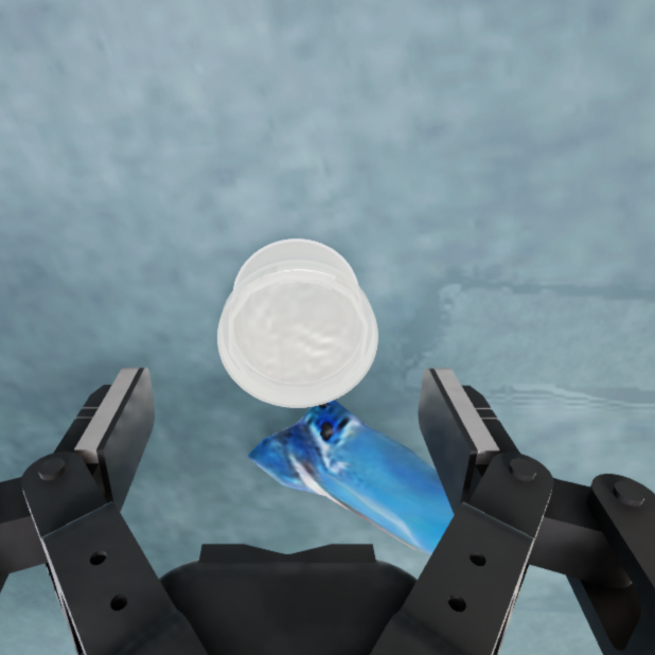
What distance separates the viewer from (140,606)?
0.07m

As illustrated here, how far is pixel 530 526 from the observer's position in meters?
0.09

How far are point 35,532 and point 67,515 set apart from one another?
15mm

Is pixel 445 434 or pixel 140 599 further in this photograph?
pixel 445 434

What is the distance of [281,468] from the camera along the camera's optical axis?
237 millimetres

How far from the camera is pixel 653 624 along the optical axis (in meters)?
0.08

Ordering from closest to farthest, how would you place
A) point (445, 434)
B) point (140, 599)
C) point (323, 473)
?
1. point (140, 599)
2. point (445, 434)
3. point (323, 473)

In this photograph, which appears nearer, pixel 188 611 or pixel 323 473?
pixel 188 611

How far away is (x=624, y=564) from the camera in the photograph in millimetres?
91

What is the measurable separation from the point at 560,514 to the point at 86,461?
10.2cm

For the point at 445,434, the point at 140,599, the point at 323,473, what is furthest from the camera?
the point at 323,473

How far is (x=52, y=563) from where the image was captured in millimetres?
72

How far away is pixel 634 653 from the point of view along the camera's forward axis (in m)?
0.09

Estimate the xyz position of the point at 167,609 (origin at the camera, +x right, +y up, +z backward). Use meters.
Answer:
(-0.023, -0.042, -0.067)

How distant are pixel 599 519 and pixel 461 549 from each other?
3.6 cm

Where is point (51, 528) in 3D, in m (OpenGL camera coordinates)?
(-0.051, -0.038, -0.083)

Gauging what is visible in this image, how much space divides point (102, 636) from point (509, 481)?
7.8 cm

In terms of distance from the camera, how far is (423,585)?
7.4cm

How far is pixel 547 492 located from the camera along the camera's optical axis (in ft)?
0.33

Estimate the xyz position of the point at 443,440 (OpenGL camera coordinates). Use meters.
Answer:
(0.029, -0.032, -0.129)

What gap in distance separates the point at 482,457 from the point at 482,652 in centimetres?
4.9

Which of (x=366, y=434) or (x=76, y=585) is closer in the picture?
(x=76, y=585)
